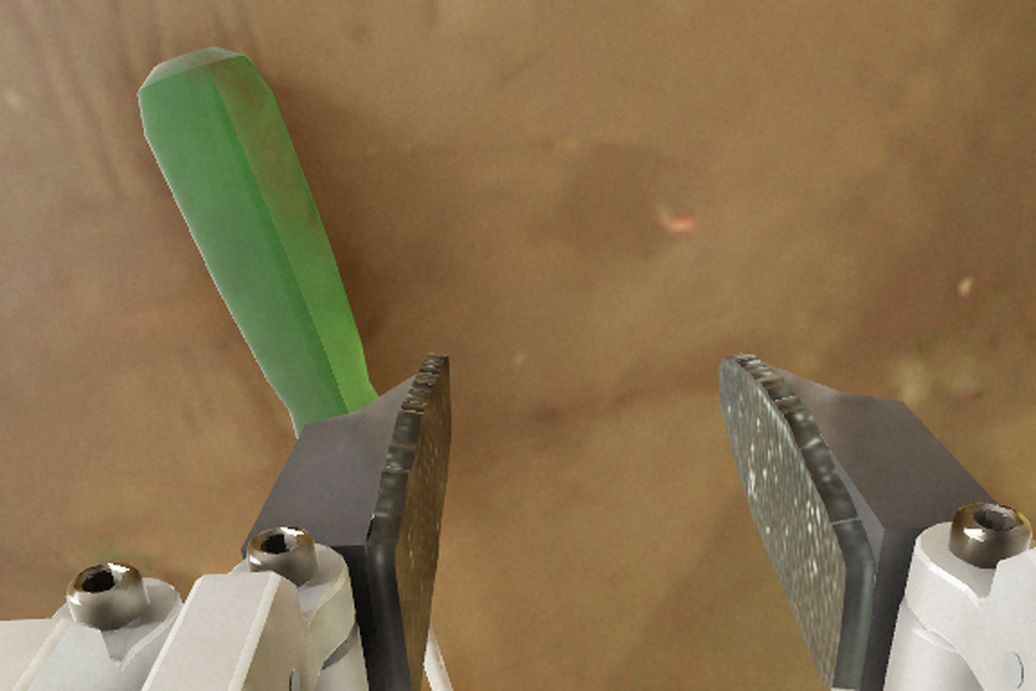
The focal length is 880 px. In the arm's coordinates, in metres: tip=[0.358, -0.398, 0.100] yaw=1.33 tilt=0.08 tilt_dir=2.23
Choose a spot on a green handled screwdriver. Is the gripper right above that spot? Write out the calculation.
Green handled screwdriver: at (236, 198)
Where the gripper would land: (552, 287)
Gap right in the image ≈ -0.059 m
Gap up in the image ≈ 0.025 m
Image right, in the arm's axes = (cos(yaw), sin(yaw)) = (cos(1.33), sin(1.33)) = (0.238, 0.971)
Image up, in the arm's axes = (-sin(yaw), cos(yaw)) = (-0.971, 0.238)
Move = gap right × image right + gap up × image up = -0.059 × (0.238, 0.971) + 0.025 × (-0.971, 0.238) = (-0.038, -0.051) m
New position = tip + move = (0.358, -0.398) + (-0.038, -0.051) = (0.320, -0.449) m
Length of the move = √((-0.038)² + (-0.051)²) = 0.064 m
Lined up (within 0.02 m)? 0.064 ≥ 0.02, so no
